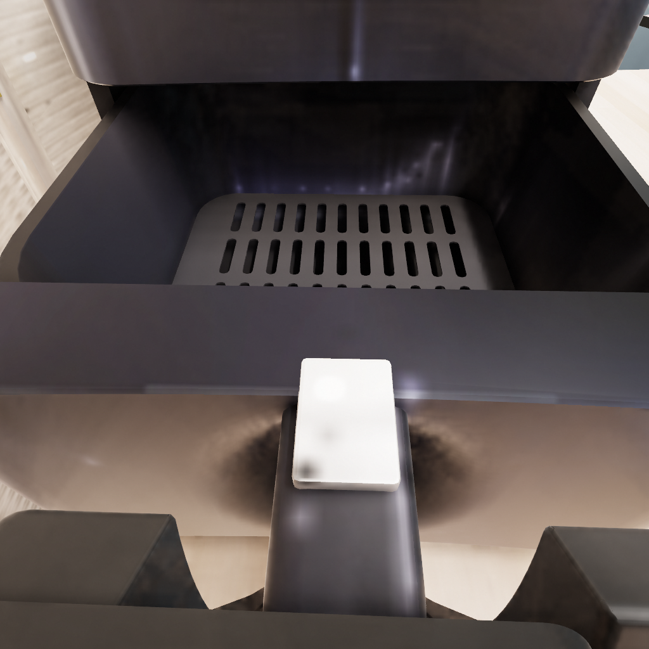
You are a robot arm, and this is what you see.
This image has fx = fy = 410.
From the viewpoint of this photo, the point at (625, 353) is 10.5 cm away.
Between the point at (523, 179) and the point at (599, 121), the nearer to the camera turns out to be the point at (523, 179).
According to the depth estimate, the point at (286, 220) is 31.3 cm from the camera.
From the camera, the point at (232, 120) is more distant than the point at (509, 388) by 20.0 cm.
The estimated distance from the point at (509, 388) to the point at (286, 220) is 24.5 cm.
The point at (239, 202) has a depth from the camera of 32.8 cm.
